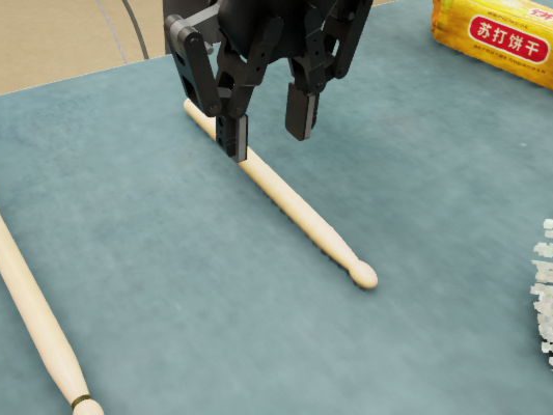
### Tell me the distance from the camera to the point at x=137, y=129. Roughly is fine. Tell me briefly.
Around 52 cm.

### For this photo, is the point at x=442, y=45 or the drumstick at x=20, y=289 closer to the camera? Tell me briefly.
The drumstick at x=20, y=289 is the nearer one.

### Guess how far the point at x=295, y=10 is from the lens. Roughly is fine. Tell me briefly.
About 37 cm from the camera.

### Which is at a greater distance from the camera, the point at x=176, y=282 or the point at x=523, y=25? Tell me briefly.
That's the point at x=523, y=25.

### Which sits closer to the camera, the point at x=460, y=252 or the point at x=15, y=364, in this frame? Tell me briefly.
Looks like the point at x=15, y=364.

